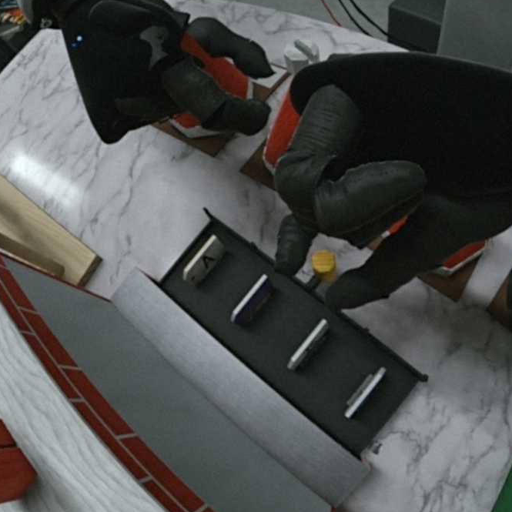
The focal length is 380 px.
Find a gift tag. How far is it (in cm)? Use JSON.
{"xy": [255, 298], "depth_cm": 32.9}
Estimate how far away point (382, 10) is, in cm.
134.1
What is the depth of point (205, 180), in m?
0.406
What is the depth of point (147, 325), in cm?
32.5
